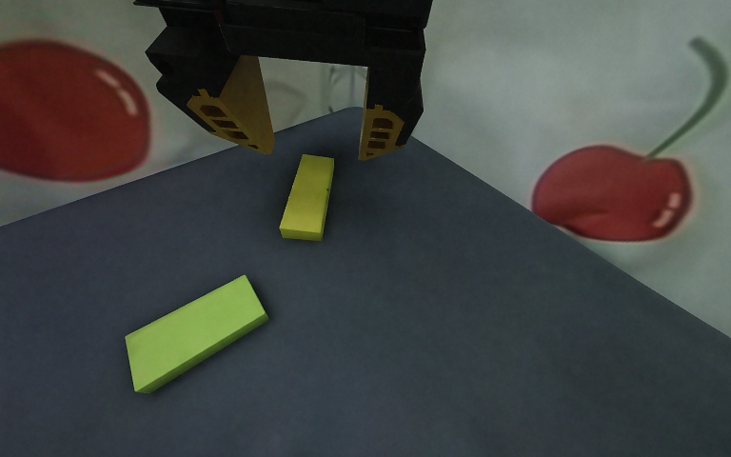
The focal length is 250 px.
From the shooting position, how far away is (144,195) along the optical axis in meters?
0.205

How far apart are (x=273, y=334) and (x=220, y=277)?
0.055 metres

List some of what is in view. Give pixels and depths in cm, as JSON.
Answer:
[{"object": "light green block", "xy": [148, 363], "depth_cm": 12.2}, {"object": "yellow long block", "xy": [295, 224], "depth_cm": 18.5}]

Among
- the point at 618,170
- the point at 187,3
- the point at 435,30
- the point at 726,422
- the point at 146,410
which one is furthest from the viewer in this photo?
the point at 435,30

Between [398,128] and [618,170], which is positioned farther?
[618,170]

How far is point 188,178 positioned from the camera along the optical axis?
222mm

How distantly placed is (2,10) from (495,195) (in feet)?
1.149

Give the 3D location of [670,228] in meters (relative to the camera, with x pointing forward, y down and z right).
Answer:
(0.196, 0.000, 0.238)

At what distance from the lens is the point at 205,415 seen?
0.122m

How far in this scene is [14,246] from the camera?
0.548ft

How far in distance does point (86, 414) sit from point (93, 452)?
0.018 meters

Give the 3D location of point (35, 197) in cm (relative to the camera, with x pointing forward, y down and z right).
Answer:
(18.8, -2.3, -24.7)

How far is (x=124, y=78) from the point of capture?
18.0 cm

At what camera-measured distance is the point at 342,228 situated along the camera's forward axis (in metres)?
0.203

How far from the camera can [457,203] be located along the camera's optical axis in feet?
0.772

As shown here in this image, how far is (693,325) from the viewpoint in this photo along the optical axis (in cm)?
17.8

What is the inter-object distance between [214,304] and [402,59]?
0.153m

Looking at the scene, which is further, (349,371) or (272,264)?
(272,264)
